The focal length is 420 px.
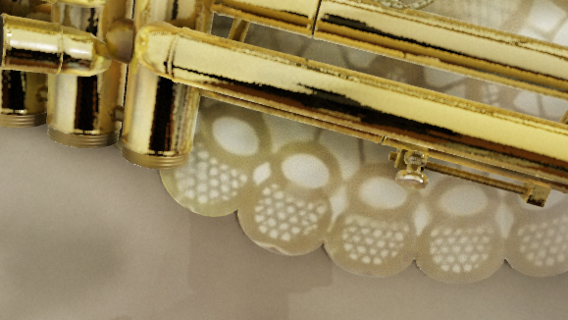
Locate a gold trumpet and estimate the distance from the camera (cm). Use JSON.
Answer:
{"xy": [62, 42], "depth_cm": 10.6}

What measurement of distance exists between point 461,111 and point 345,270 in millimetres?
86

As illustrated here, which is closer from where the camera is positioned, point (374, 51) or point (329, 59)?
point (374, 51)

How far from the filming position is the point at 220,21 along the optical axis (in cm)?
15.1

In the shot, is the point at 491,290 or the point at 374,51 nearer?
the point at 374,51

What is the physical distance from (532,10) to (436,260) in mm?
99

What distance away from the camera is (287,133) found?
15.5cm

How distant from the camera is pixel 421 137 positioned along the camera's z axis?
9.7 centimetres

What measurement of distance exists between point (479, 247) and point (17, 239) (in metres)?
0.17

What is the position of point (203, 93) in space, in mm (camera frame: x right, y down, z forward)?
(-23, -19, 122)

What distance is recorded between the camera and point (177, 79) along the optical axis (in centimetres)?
10.2

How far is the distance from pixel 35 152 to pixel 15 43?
64 mm

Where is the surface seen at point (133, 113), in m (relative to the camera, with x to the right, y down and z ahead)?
(-0.042, -0.013, 0.118)

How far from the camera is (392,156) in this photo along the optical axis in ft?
0.41

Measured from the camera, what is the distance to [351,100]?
0.10 metres

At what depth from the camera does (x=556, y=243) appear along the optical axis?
0.536ft

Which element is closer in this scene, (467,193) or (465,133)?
(465,133)

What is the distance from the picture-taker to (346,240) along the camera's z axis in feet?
0.52
